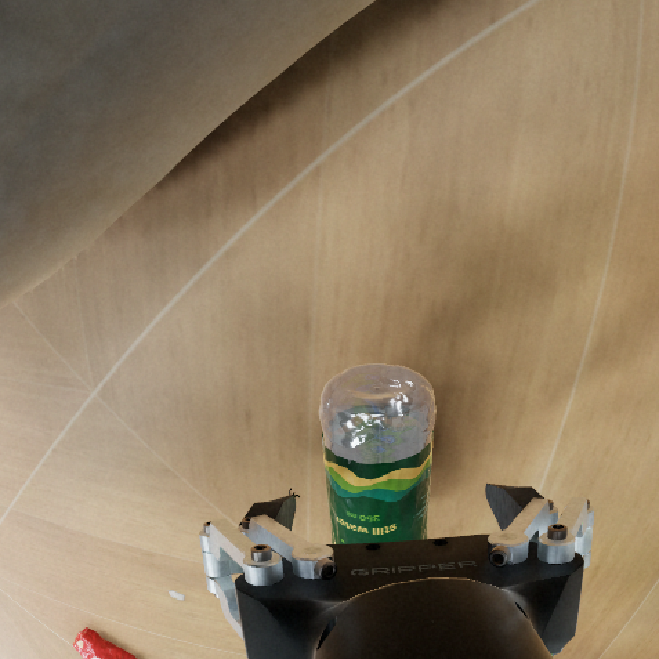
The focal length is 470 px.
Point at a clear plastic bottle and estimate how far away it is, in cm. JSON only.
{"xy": [395, 408], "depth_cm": 19.7}
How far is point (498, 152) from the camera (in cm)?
19.1
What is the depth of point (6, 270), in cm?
9.2
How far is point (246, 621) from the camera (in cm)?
10.5
